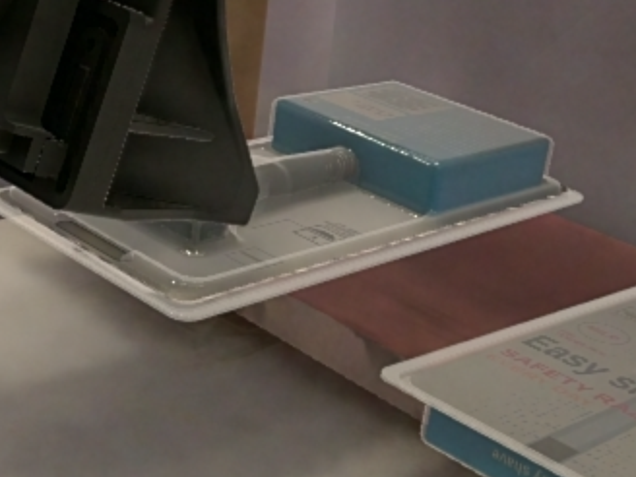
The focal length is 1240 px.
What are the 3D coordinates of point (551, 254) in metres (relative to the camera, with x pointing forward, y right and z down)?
(0.546, 0.103, 0.007)

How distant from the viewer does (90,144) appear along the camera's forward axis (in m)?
0.29

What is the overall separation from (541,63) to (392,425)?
31.2 cm

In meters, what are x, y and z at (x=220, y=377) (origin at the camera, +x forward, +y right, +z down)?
(0.467, -0.037, 0.052)

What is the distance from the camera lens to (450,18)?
73.1 cm

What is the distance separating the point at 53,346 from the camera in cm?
47.5

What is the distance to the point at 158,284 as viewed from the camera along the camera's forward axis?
338mm

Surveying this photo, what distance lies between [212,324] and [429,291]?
0.09 meters

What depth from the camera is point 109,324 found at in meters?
0.50

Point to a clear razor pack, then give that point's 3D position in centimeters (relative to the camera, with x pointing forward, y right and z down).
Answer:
[363,150], at (42.3, 1.6, -3.0)

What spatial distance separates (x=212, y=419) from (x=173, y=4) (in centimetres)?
17.3

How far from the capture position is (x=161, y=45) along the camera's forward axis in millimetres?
315

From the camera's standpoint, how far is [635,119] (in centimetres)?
65.7

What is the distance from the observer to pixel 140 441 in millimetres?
417
